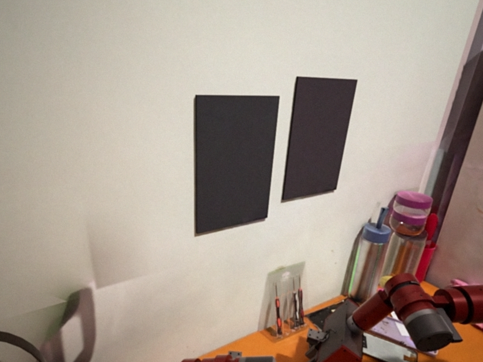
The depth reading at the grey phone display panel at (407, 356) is 80.0 cm.
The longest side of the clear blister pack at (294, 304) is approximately 18.5 cm.
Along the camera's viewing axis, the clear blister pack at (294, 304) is 84.4 cm out.
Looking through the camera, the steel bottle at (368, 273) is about 93.7 cm away.
